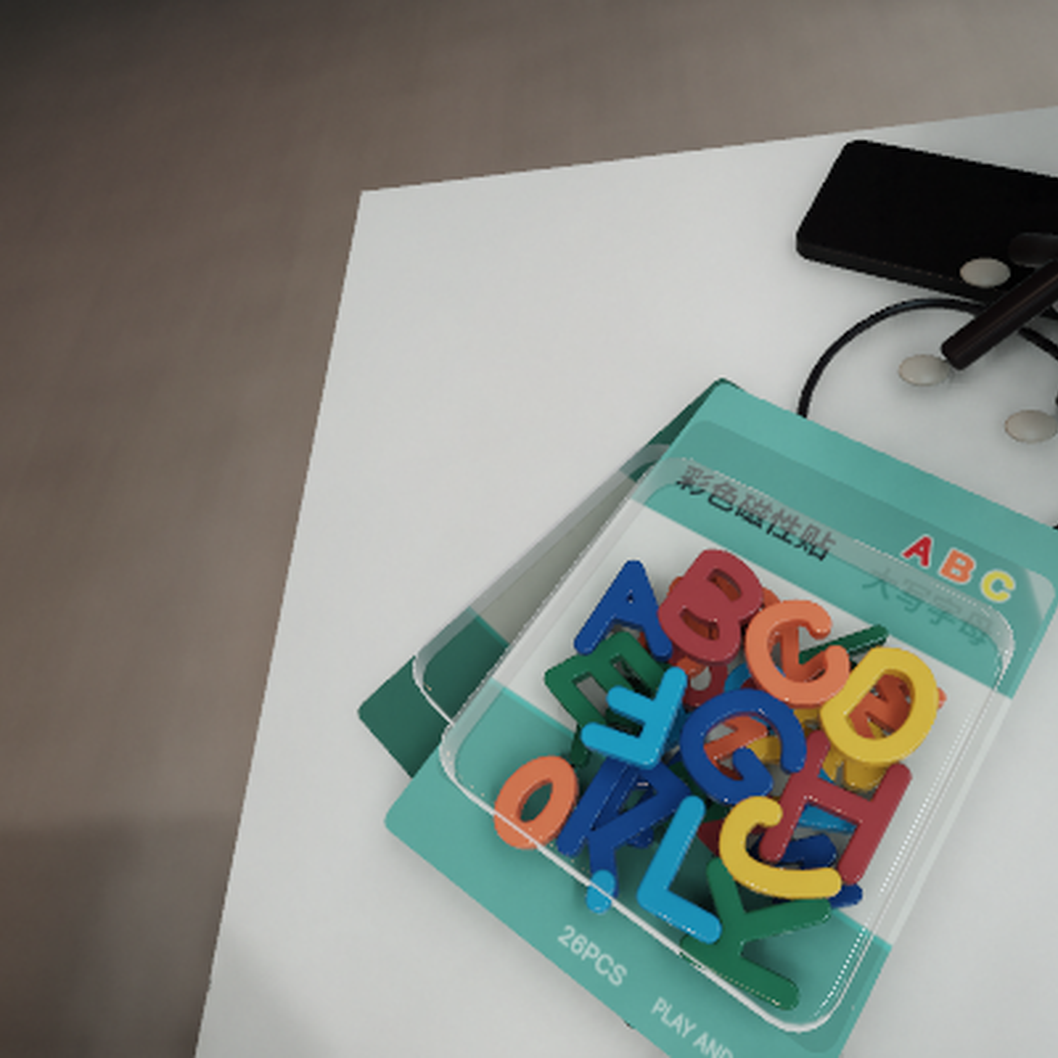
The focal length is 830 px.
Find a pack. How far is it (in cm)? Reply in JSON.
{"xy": [726, 778], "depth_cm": 21.6}
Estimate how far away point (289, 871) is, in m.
0.258
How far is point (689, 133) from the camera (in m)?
1.605
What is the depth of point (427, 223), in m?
0.405
